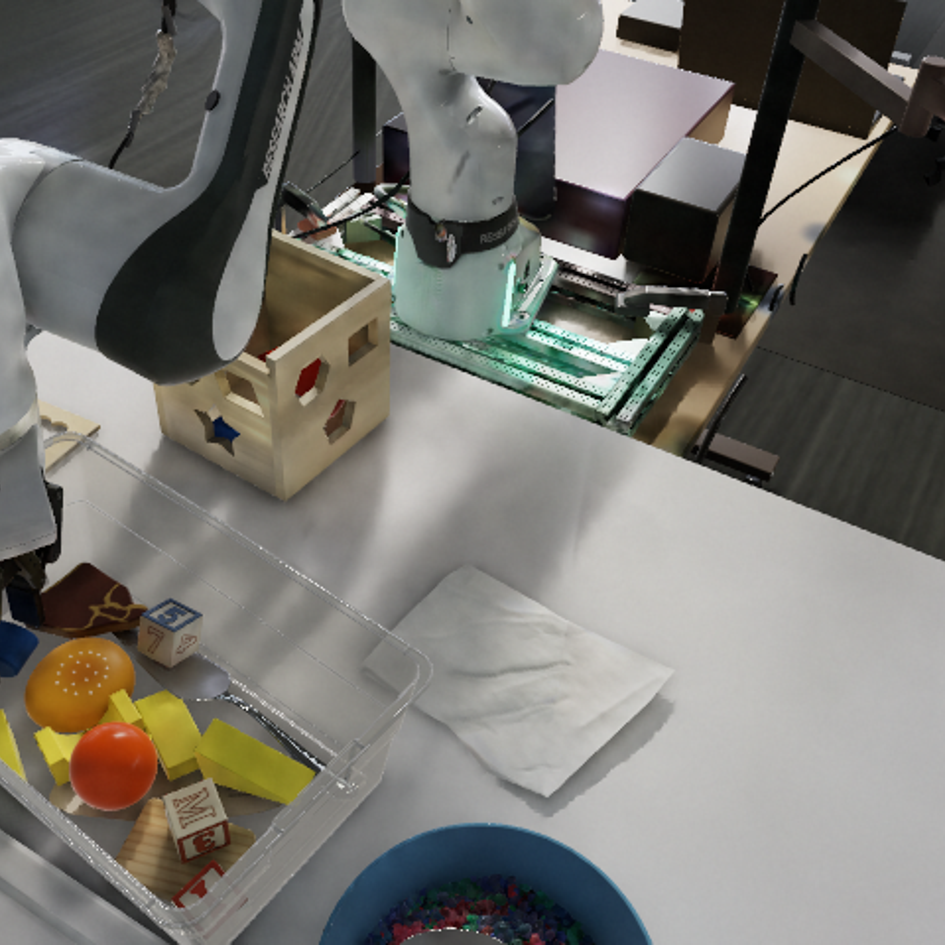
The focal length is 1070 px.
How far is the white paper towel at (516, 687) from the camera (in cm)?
74.0
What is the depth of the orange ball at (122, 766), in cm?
60.1
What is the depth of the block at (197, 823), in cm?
62.0
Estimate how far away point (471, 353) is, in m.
1.179
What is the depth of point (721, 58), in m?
1.688
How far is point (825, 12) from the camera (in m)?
1.543
